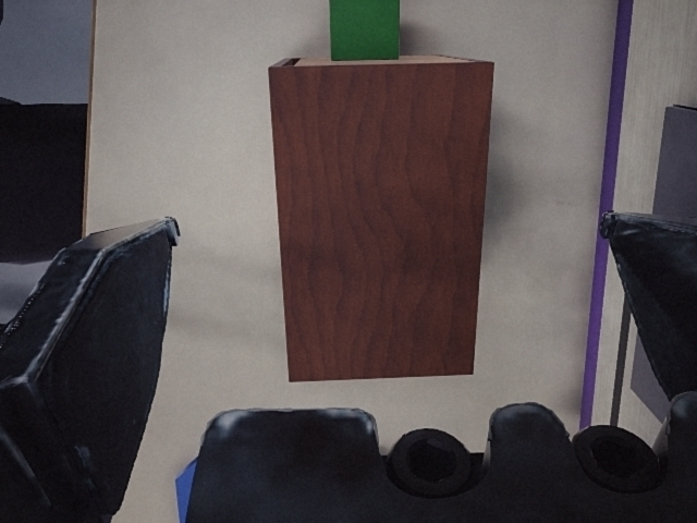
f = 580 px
Question: Tell me the distance between the camera and the box at (368, 223).
Answer: ~156 millimeters

Question: How far back from the lens is the surface at (545, 336)?
Answer: ~249 millimeters

Question: Which one is deeper in the image, the surface at (402, 184) or the surface at (505, 142)?
Answer: the surface at (505, 142)

Question: What's the distance to the surface at (414, 275) from the camera position?
Answer: ~162 millimeters

Question: Checking: how far is the surface at (545, 336) from the box at (368, 223)?
Answer: ~129 millimeters

